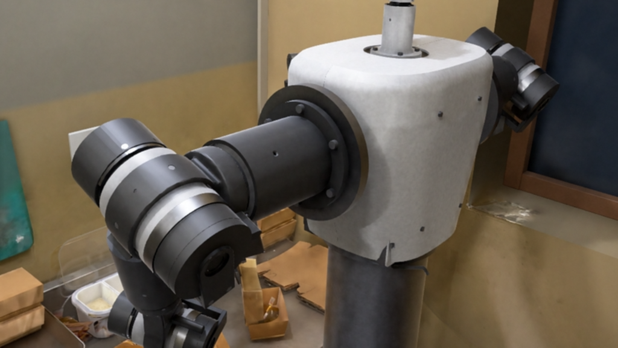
> I'm trying to tell which is farther from the camera, the flattened brown cardboard boxes at x=282, y=266 or the brown box at x=21, y=328.
a) the flattened brown cardboard boxes b) the brown box
a
> I'm trying to tell which is farther from the camera, the spot at x=23, y=209 or the spot at x=214, y=218.
a) the spot at x=23, y=209 b) the spot at x=214, y=218
a
> I'm trying to tell which is farther from the camera, the spot at x=443, y=240 or the spot at x=4, y=308.
a) the spot at x=4, y=308 b) the spot at x=443, y=240
a
